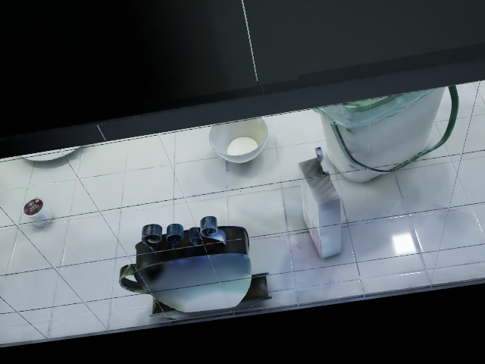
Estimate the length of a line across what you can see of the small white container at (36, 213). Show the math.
Real size: about 6.0 cm
Edge pixels: (29, 199), (42, 225)
Size in pixels = sqrt((42 - 29)^2 + (225 - 199)^2) = 29 px
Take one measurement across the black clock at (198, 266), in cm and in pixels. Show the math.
Real size: about 21.1 cm
Edge pixels: (119, 277), (250, 259)
Size in pixels = sqrt((250 - 119)^2 + (277 - 259)^2) = 132 px
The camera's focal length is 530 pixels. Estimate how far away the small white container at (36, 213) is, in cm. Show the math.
Distance = focal length * real size / size in pixels = 530 * 6.0 / 29 = 109.7 cm
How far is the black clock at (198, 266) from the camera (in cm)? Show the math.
Distance = focal length * real size / size in pixels = 530 * 21.1 / 132 = 84.7 cm
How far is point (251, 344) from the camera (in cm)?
106.8
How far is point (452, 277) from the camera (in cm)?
88.2
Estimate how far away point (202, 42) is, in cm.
46.9
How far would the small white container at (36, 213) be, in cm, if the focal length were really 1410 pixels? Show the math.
Distance = focal length * real size / size in pixels = 1410 * 6.0 / 29 = 291.7 cm
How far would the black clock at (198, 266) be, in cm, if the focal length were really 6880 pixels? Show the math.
Distance = focal length * real size / size in pixels = 6880 * 21.1 / 132 = 1099.8 cm
